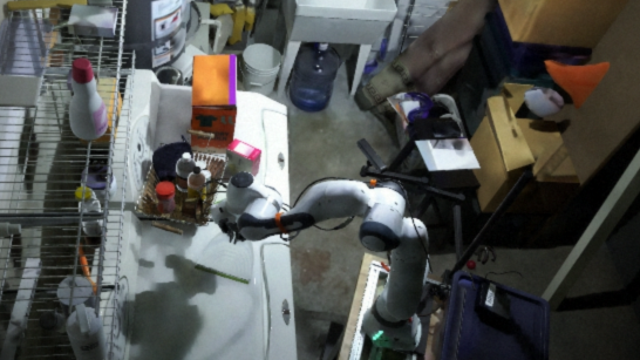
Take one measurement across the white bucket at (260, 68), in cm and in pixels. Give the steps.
Actual size ≈ 22.3 cm
Endpoints: (242, 64), (277, 73)
Size in the image = √((277 − 242)² + (73 − 64)²) = 36 px
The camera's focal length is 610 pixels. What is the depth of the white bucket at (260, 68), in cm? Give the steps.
Distance from the camera = focal length × actual size / size in the image = 610 × 22.3 / 36 = 377.9 cm
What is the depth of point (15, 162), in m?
1.906
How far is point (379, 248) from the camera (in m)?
1.696
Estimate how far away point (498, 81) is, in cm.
334.0
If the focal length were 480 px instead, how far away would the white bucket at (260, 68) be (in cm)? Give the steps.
Distance from the camera = focal length × actual size / size in the image = 480 × 22.3 / 36 = 297.3 cm
